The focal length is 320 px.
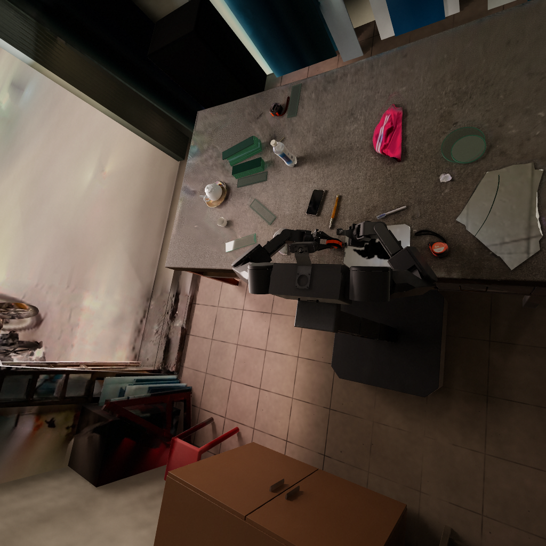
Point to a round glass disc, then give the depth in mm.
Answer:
(468, 147), 1391 mm

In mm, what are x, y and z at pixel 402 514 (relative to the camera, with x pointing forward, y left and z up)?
(1752, -701, -1305)

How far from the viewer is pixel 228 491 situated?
1.679 m

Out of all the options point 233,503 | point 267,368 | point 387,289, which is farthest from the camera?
point 267,368

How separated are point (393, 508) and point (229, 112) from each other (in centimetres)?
267.7

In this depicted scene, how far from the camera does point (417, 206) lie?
146.3 centimetres

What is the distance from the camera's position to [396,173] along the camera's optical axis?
1.551m

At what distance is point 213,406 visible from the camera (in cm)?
277.6

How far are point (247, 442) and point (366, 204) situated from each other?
2005 millimetres

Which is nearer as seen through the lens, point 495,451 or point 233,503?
point 233,503

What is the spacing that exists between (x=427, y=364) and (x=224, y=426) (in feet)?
5.638

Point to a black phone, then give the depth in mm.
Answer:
[314, 211], 1741 mm

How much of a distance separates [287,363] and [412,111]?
1.829 m

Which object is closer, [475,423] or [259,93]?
[475,423]

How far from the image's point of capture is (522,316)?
178.0 cm

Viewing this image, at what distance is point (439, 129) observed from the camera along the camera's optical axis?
1486mm

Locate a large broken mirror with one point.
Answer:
[488,217]

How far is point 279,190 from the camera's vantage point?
1.922 metres

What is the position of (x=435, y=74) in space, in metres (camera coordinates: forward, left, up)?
(1.556, -0.778, 0.952)

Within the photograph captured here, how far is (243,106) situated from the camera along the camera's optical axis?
226.2 centimetres

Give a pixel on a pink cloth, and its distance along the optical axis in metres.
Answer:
(391, 136), 1.588 metres
